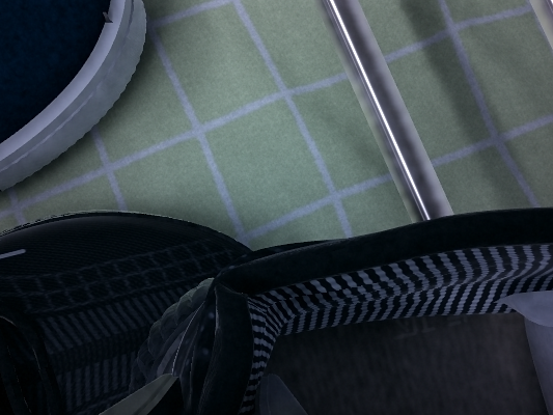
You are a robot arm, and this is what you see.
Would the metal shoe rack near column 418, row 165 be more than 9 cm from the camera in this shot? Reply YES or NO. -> YES.
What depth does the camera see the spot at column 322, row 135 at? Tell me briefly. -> The camera is separated from the spot at column 322, row 135 by 24.4 cm.
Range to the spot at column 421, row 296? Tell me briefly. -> Along the camera's viewing axis, the spot at column 421, row 296 is 13.1 cm out.
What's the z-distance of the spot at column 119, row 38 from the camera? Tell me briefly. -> The distance between the lens and the spot at column 119, row 38 is 21.9 cm.
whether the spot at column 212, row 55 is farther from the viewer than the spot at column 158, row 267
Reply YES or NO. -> YES.
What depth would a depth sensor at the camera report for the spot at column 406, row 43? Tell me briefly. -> The camera sees the spot at column 406, row 43 at a depth of 24.9 cm.
